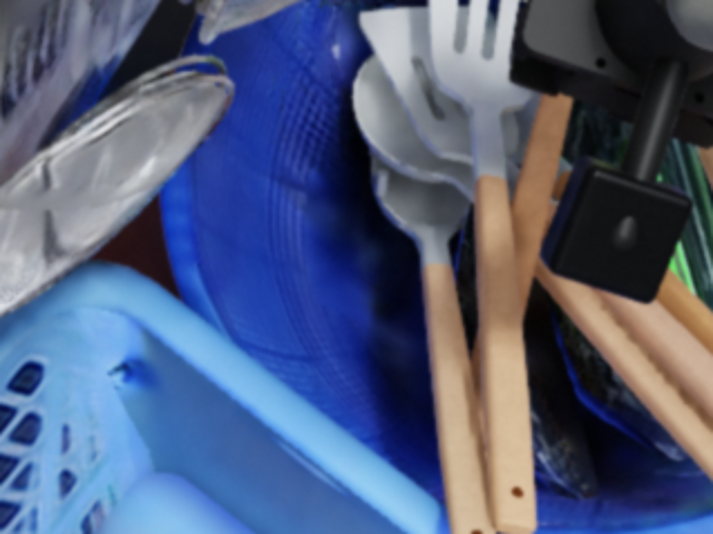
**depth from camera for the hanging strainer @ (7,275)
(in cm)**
53.0 centimetres

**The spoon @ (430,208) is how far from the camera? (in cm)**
82.6 centimetres

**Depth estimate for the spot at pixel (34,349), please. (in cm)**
71.3 centimetres

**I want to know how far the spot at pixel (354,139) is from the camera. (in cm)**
84.7 centimetres

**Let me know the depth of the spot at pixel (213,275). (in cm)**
71.5 centimetres

